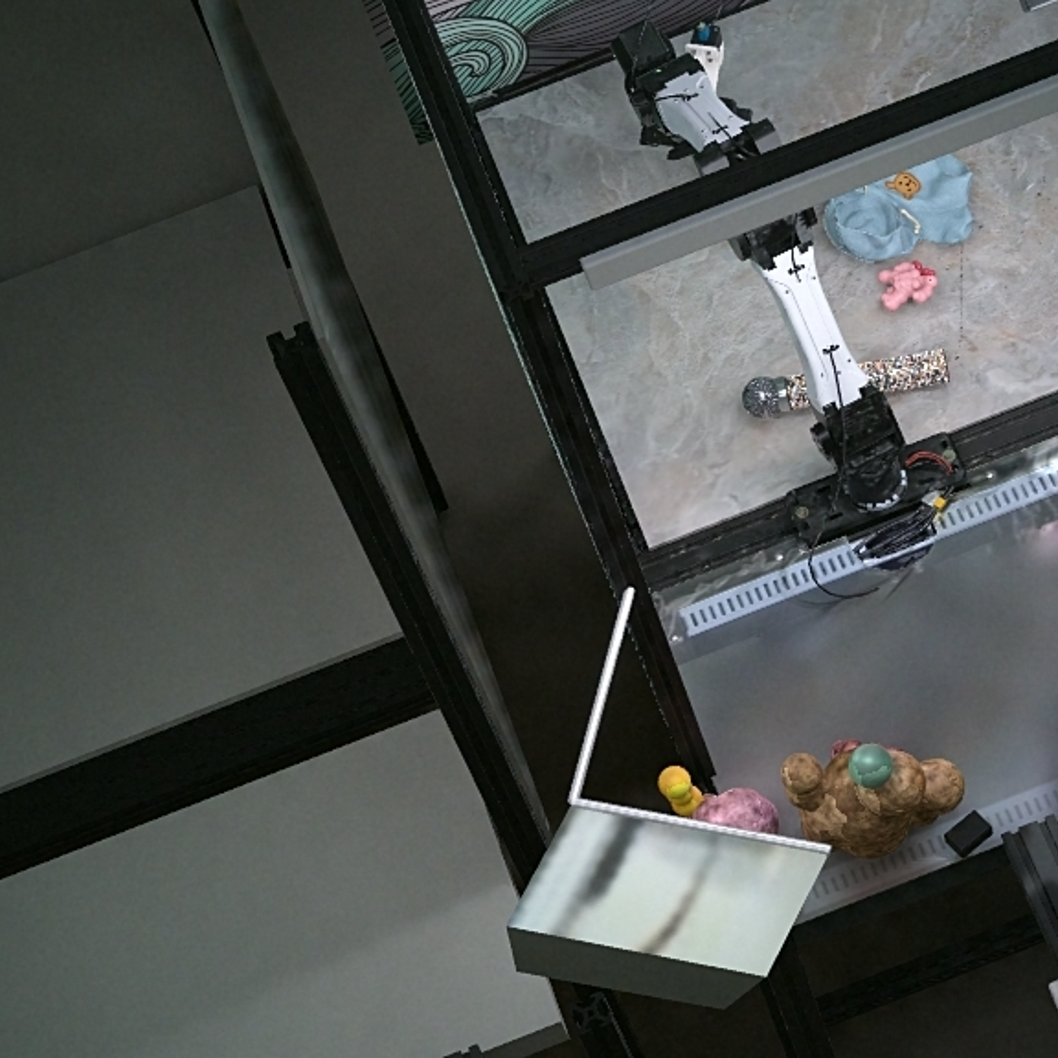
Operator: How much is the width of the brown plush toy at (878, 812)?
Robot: Approximately 17 centimetres.
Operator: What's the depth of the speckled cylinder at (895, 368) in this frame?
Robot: The depth is 428 centimetres.
